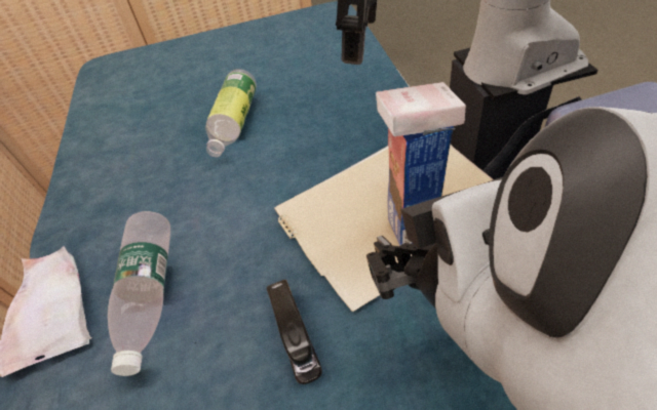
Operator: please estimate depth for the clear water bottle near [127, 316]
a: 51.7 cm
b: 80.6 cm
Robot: a
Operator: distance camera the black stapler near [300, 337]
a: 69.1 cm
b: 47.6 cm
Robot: b
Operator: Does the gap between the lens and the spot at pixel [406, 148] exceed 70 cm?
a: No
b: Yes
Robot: a
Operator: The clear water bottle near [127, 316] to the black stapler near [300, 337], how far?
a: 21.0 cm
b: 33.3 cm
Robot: a
